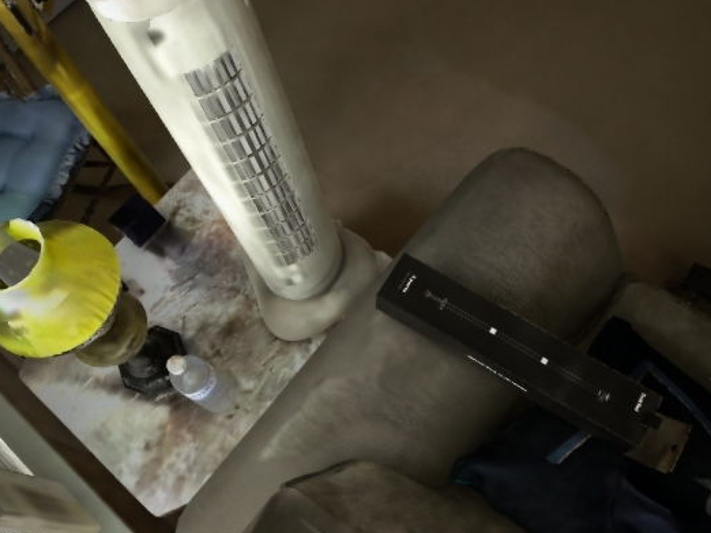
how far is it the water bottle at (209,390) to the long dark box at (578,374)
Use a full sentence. The distance from the water bottle at (209,390) to the long dark box at (578,374) is 596 mm.
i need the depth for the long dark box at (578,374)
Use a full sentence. The range from the camera to the long dark box at (578,374) is 992 mm.
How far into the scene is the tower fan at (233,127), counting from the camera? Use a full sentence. From where the picture was taken, the tower fan at (233,127) is about 831 mm away.
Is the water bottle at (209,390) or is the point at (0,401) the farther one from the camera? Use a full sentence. Of the water bottle at (209,390) and the point at (0,401), the one sitting further away is the point at (0,401).
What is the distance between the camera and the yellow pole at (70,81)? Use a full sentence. From the viewpoint of this photo, the yellow pole at (70,81) is 1347 mm away.
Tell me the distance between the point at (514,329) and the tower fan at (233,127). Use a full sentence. A straight line from the point at (514,329) to the tower fan at (233,127) would be 504 mm long.
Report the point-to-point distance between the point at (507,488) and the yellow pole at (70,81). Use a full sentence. The direct distance between the point at (507,488) and the yellow pole at (70,81) works out to 1101 mm.
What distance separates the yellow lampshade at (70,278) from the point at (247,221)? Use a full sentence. A string stretched from the yellow lampshade at (70,278) to the point at (247,221) would measure 253 mm.
